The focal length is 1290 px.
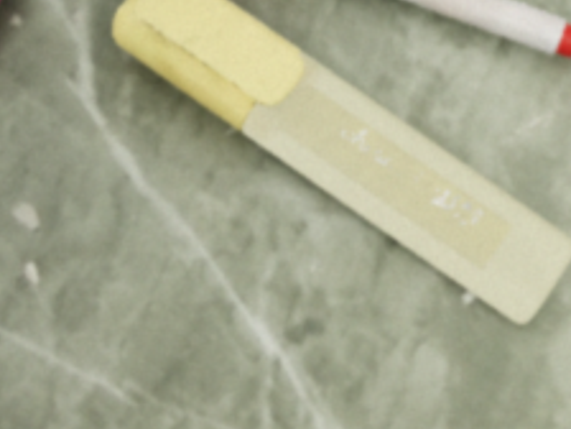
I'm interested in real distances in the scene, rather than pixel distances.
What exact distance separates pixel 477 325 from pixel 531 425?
26mm

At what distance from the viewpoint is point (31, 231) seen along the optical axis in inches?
11.83

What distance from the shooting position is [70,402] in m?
0.29

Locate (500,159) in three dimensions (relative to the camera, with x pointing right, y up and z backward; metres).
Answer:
(0.052, 0.013, -0.310)

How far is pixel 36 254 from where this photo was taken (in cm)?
29.9

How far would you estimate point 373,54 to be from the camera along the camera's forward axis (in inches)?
12.48

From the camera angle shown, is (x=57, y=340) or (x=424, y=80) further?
(x=424, y=80)

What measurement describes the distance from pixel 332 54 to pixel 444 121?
0.03 meters

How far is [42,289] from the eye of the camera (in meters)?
0.30

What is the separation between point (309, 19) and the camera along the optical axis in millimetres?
319

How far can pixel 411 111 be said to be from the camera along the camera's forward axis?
31.3 cm

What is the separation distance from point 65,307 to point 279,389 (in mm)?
51

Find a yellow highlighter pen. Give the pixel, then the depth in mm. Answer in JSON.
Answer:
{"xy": [452, 238], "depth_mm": 288}

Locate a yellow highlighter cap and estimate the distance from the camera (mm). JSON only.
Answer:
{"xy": [215, 31], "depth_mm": 297}

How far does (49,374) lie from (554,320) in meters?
0.12

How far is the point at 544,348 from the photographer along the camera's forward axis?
0.30m

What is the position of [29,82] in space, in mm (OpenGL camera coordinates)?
(-60, 31, -311)
